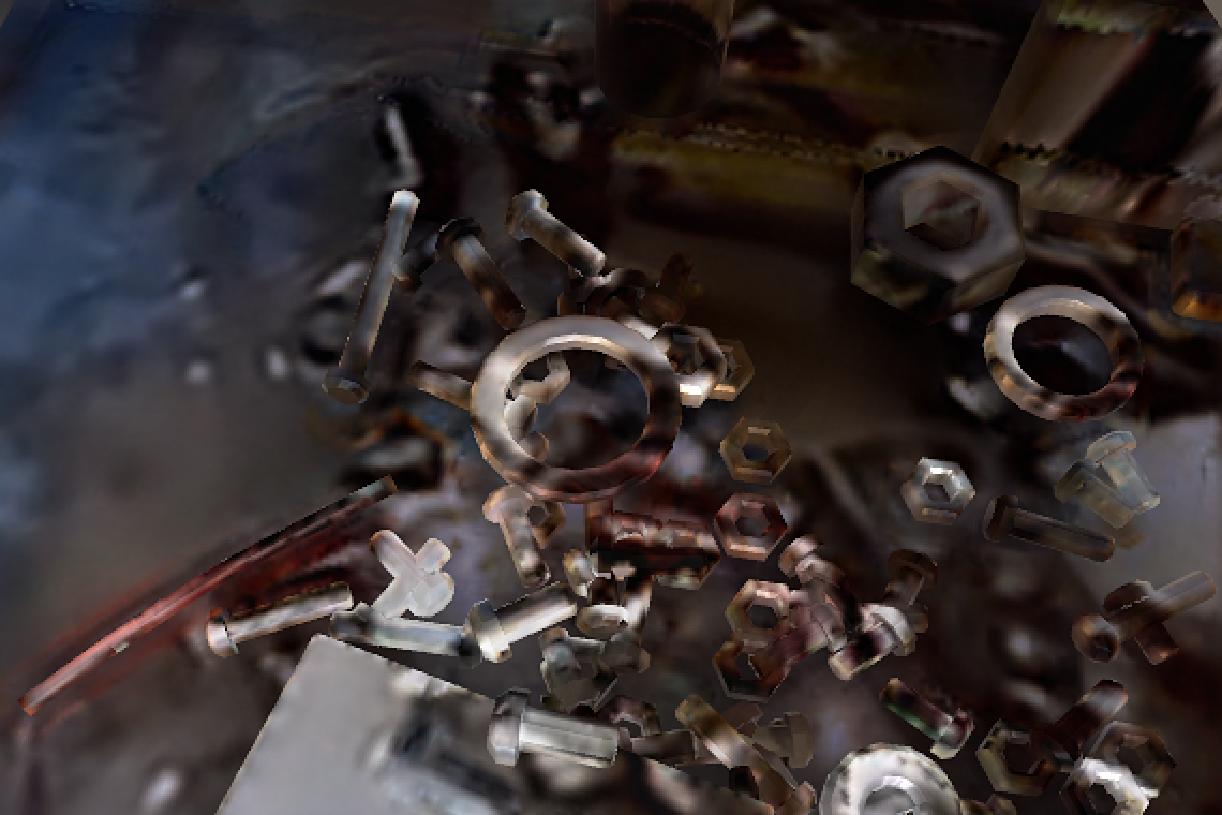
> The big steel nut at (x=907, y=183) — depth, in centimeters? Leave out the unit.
13
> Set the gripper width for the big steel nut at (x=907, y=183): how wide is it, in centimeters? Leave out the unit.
2
